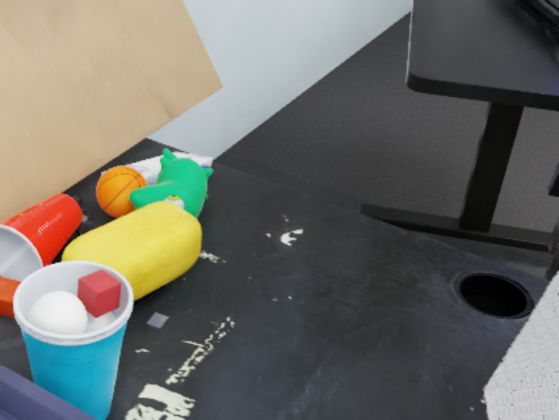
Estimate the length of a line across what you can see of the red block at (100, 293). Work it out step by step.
Real span ≈ 3.4 cm
Opposite edges: (92, 273), (108, 312)
Span in pixels = √((108 - 92)² + (312 - 273)²) = 42 px
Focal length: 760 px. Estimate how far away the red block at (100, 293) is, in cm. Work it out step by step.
Distance from the camera = focal length · real span / span in pixels = 760 · 3.4 / 42 = 61.5 cm
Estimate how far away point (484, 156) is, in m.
2.014
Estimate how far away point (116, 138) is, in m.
0.978
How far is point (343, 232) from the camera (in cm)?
92.9
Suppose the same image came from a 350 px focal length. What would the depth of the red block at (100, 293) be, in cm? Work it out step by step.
Distance from the camera = focal length · real span / span in pixels = 350 · 3.4 / 42 = 28.3 cm
